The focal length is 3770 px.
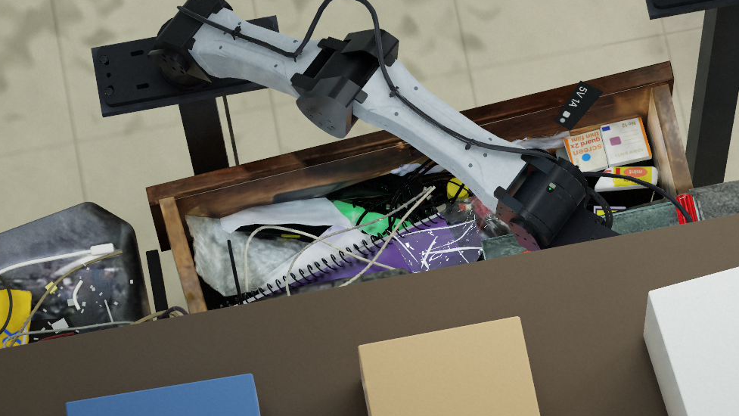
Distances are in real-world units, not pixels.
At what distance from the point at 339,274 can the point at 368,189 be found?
0.363 feet

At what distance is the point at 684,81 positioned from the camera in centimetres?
504.3

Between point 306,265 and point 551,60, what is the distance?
2.862ft

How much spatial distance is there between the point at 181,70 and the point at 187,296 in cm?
26.7

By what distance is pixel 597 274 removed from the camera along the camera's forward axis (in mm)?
3497

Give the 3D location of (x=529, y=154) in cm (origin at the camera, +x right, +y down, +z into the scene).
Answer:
(16.0, -5.3, 376.6)

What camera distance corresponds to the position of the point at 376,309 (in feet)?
11.459

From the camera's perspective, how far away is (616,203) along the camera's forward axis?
434.5 cm

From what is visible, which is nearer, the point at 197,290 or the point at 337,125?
the point at 337,125

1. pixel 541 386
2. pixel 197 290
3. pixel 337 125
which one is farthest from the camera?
pixel 197 290

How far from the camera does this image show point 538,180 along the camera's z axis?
376.9 centimetres

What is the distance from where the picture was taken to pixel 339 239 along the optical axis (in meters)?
4.290

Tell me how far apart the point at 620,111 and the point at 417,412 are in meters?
1.007

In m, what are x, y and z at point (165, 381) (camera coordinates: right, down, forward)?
(-0.188, 0.160, 3.476)

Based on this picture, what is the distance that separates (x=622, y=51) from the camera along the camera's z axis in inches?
199.17

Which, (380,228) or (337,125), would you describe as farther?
(380,228)

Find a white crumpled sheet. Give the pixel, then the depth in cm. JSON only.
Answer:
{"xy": [317, 209], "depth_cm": 429.1}

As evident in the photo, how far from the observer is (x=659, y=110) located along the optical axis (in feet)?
13.883
